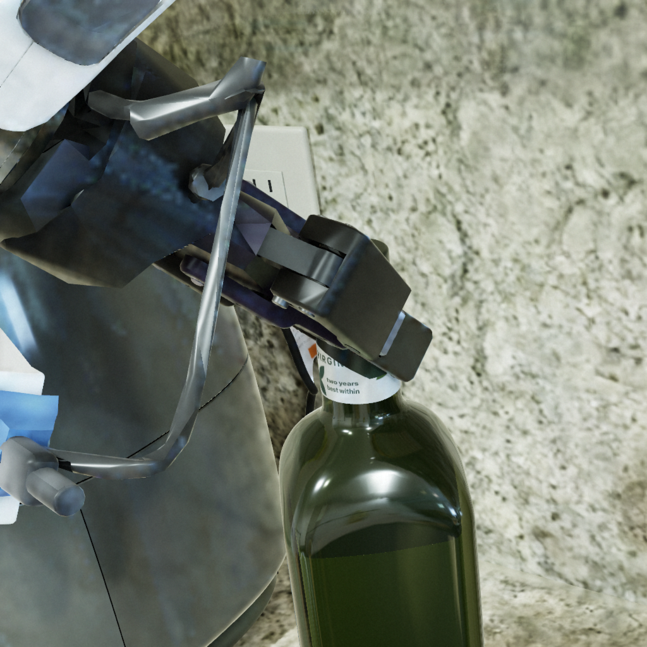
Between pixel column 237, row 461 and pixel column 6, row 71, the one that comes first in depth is pixel column 6, row 71.
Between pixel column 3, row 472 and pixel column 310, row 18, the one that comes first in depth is pixel column 3, row 472.
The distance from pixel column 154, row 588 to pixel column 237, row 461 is 91 mm.
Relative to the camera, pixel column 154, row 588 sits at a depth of 634 mm.
